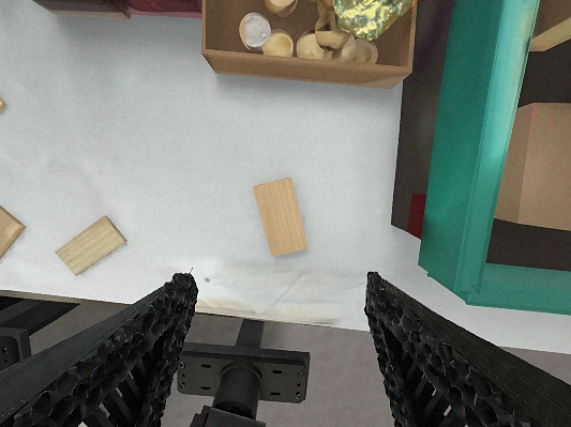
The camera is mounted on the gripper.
**The gripper must shift which way to line up with the small round container near [259, 35], left or right? Use a full sentence.**
To line up with the small round container near [259, 35], the gripper must shift left.

**Would the small round container near [259, 35] remain out ahead of the end effector after it moves 7 inches forward?**
Yep.

**To have my jaws aim straight at the brown tray near [225, 32], which way in my camera view: up or down? Use a full sentence.**
Seen from the hand camera, aiming at the brown tray near [225, 32] calls for a shift up.

**Along the gripper's pointing direction, how far is the fingertip plane from the brown tray near [225, 32]? Use a full sentence.**
Along the tool axis, the brown tray near [225, 32] sits beyond the tool tip by 10.9 inches.

**on the wrist cam picture how far up or down is the small round container near [259, 35] from where the fingers aim
Use a full sentence.**
The TCP, moving up or down in the tool frame to center on the small round container near [259, 35], needs to go 5.5 inches up.

